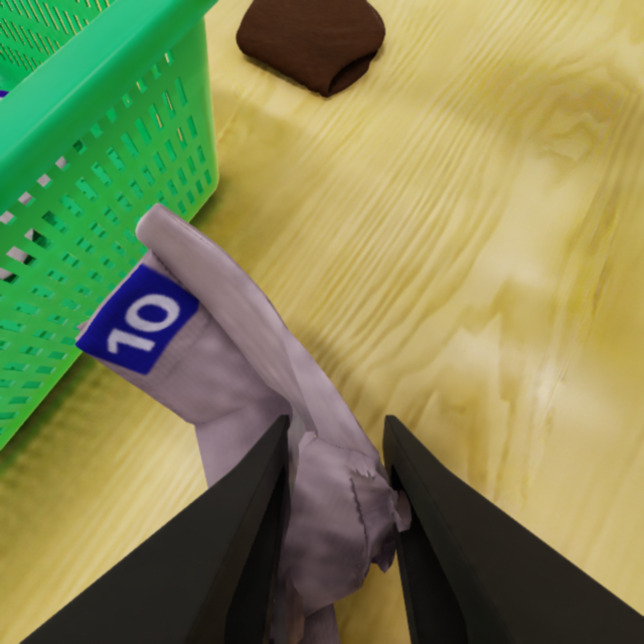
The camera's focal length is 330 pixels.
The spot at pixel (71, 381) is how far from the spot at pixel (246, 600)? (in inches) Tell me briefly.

Straight-line distance, the spot at pixel (246, 600) to the spot at pixel (71, 381): 5.7 inches.

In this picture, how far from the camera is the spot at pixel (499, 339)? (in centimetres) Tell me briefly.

Relative to the camera, the spot at pixel (499, 339) sits at a depth of 16.7 centimetres.

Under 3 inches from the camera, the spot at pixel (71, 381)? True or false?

False.

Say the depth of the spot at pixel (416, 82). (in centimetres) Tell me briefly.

Measured from the camera, the spot at pixel (416, 82) is 22.9 centimetres away.

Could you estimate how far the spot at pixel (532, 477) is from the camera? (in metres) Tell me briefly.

Relative to the camera, the spot at pixel (532, 477) sits at a depth of 0.146 metres.

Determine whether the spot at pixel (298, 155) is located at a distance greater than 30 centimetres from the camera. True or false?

False.

